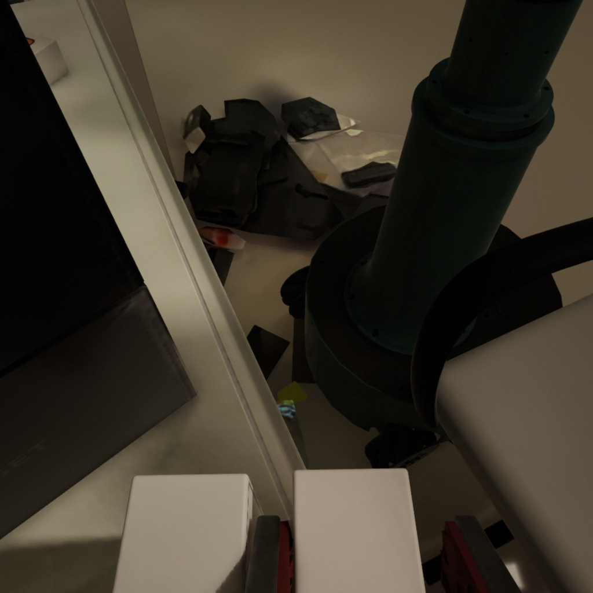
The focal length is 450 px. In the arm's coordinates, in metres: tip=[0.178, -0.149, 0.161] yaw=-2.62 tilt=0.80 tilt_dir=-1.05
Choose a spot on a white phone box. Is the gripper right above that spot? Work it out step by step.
White phone box: at (49, 72)
Where the gripper would land: (341, 565)
Gap right in the picture ≈ -0.231 m
Gap up in the picture ≈ 0.365 m
Picture right, in the arm's axes = (cos(yaw), sin(yaw)) = (cos(-2.62), sin(-2.62)) = (-0.867, -0.498)
Picture up, in the arm's axes = (-sin(yaw), cos(yaw)) = (0.498, -0.867)
Move = gap right × picture right + gap up × picture up = -0.231 × (-0.867, -0.498) + 0.365 × (0.498, -0.867) = (0.382, -0.201) m
Target = tip + move = (0.178, -0.149) + (0.382, -0.201) = (0.560, -0.350) m
Distance to move = √(0.382² + (-0.201)²) = 0.432 m
Lined up (within 0.02 m)? 0.432 ≥ 0.02, so no
